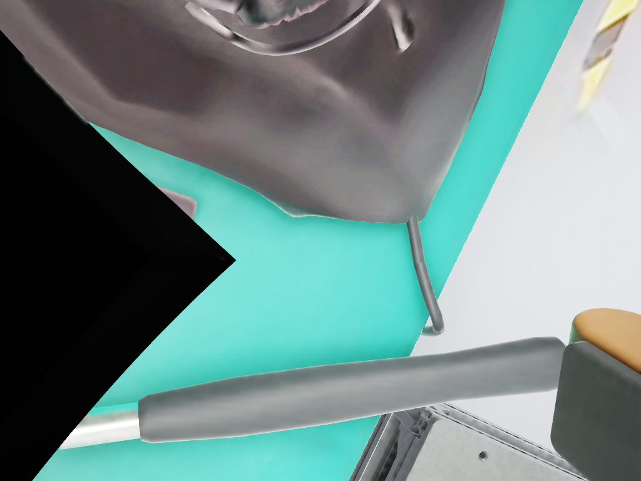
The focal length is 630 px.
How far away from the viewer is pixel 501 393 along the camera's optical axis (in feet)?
0.738

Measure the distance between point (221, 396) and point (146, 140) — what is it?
84 millimetres

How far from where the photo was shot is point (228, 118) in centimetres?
18.4

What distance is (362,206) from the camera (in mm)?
216

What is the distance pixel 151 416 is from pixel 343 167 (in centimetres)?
10.0

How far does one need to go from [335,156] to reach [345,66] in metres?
0.028

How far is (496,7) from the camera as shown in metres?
0.210

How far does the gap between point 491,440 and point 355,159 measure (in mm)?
482

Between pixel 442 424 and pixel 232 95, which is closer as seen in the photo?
pixel 232 95

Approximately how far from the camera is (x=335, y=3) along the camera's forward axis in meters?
0.187

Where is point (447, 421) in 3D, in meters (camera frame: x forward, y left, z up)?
(0.596, -0.120, -0.170)

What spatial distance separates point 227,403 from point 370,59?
117 mm

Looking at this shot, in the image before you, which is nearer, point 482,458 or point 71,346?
point 71,346

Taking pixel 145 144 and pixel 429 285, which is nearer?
pixel 145 144

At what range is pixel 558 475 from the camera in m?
0.615

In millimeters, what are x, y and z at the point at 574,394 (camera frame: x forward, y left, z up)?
(107, -43, -26)

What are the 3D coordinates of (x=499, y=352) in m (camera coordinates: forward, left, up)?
(0.226, -0.064, -0.040)

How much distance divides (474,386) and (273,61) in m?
0.128

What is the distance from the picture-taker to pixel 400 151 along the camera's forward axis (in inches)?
8.38

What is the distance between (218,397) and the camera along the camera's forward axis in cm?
20.4

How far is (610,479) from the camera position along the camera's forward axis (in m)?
0.101

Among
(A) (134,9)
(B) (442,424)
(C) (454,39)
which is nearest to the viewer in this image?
(A) (134,9)

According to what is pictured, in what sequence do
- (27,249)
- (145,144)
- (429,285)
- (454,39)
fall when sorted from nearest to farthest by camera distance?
1. (27,249)
2. (145,144)
3. (454,39)
4. (429,285)
